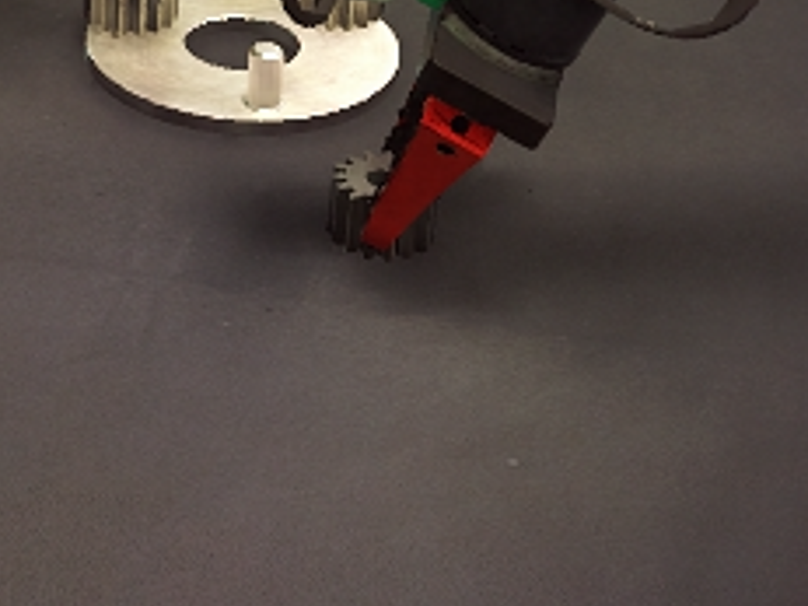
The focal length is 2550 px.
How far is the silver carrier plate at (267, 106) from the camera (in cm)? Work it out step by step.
True size: about 13.7 cm
Edge pixels: (83, 56), (397, 56)
Size in pixels = 397 - 83 = 314 px
Distance = focal length * true size / size in pixels = 2550 * 13.7 / 314 = 111.3 cm
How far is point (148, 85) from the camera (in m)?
1.083
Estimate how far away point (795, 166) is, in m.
1.053
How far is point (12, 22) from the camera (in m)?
1.147
